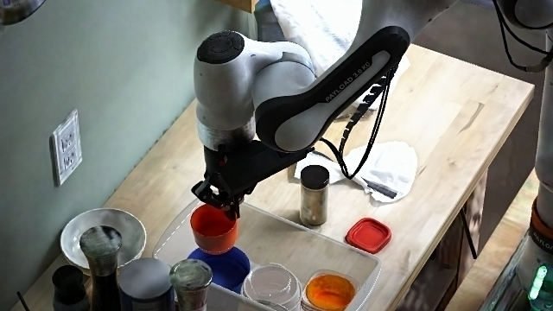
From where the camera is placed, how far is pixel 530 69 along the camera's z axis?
8.120 ft

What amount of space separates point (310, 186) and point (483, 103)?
0.47 m

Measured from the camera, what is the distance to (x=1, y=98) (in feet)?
8.20

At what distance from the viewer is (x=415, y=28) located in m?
2.38

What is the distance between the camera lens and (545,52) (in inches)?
93.45

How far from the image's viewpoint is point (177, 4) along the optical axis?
2946 millimetres

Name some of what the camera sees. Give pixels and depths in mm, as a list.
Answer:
- red lid [365, 240]: 2861 mm
- orange cup [217, 230]: 2704 mm
- white napkin [392, 157]: 2993 mm

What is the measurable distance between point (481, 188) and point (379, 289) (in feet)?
1.93

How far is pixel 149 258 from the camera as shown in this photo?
2.63 meters

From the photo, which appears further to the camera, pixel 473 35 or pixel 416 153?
pixel 473 35

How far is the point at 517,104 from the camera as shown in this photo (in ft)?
10.22

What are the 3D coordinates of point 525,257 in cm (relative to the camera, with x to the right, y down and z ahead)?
(41.1, 16.9, 278.7)

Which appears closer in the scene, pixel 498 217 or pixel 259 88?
pixel 259 88

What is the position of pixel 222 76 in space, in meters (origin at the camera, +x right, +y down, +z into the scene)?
(-0.077, -0.113, 2.424)

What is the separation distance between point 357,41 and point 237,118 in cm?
23.5

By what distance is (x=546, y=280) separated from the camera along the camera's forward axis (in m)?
2.75

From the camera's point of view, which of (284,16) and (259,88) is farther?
(284,16)

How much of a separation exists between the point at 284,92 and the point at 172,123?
2.363 ft
